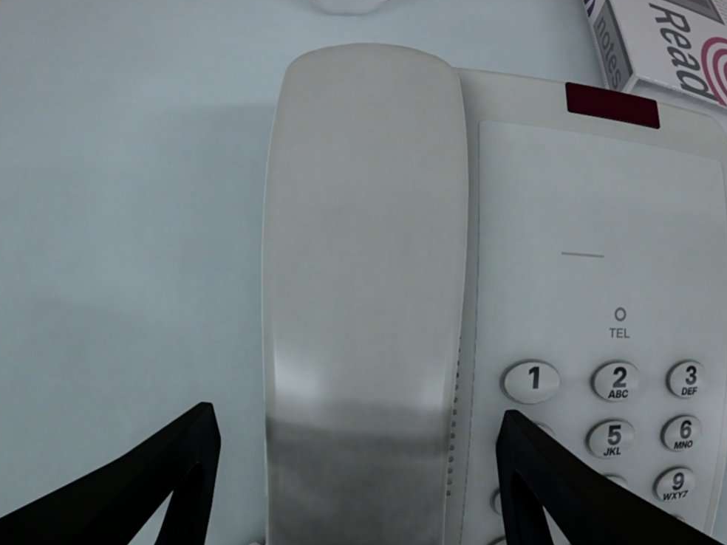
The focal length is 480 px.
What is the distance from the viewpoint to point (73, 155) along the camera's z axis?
0.219m

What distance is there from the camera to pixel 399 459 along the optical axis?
97mm

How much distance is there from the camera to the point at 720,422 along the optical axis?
0.429 feet

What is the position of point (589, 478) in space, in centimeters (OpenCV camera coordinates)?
(3.9, 3.5, 6.9)

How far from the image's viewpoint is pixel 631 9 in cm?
22.3

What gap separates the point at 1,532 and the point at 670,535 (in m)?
0.094

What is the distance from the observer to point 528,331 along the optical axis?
0.135 metres

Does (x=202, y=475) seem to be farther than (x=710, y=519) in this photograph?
No

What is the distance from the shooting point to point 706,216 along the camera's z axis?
138 mm

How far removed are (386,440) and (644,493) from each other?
0.104 meters

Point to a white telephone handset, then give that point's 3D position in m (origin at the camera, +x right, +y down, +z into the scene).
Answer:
(349, 107), at (-0.004, -0.041, 0.114)

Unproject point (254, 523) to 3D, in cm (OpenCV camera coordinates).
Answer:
(-4.1, 9.2, 15.6)

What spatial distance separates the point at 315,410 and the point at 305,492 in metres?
0.020

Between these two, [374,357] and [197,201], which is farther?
[197,201]

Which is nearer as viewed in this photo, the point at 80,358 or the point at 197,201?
the point at 80,358

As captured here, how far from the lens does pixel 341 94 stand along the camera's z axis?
0.115m

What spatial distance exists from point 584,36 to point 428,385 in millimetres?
268

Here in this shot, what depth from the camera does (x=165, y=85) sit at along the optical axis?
23.6 centimetres
